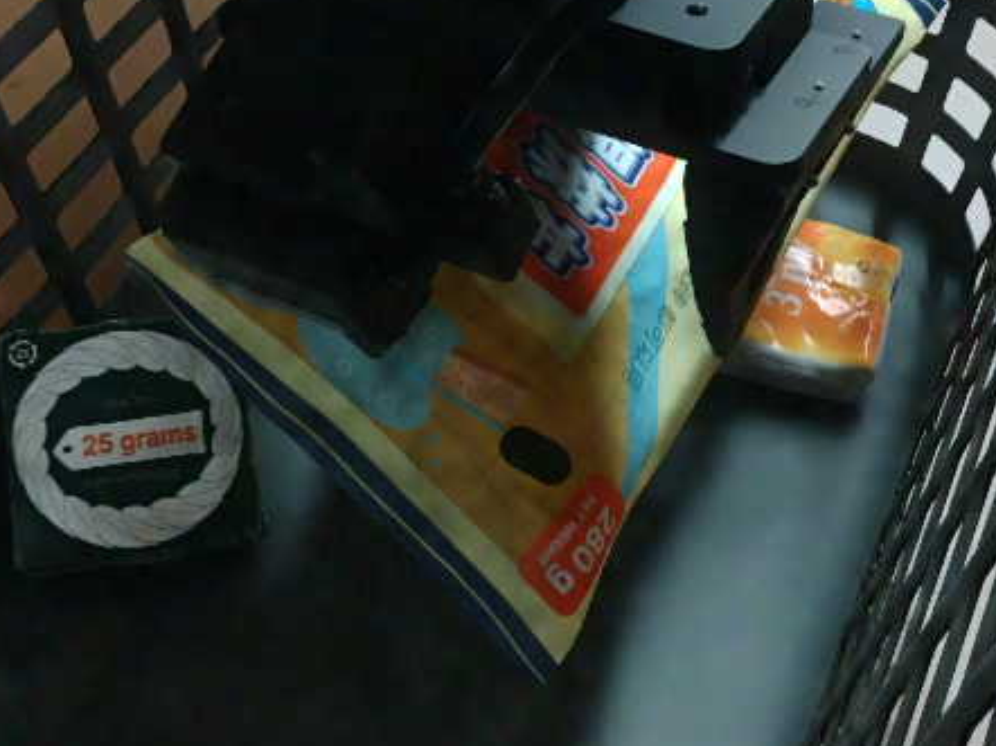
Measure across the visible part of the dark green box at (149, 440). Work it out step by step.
Actual span ≈ 6.1 cm
Edges: (6, 456), (252, 429)
Span in the image = sqrt((252 - 6)^2 + (456 - 429)^2) = 247 px
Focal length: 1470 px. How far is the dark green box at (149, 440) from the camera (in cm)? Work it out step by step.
Depth = focal length * actual span / span in the image = 1470 * 6.1 / 247 = 36.3 cm
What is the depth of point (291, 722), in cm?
37.7
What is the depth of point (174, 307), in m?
0.327
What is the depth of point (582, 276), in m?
0.322
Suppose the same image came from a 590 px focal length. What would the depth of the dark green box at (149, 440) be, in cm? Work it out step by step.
Depth = focal length * actual span / span in the image = 590 * 6.1 / 247 = 14.6 cm
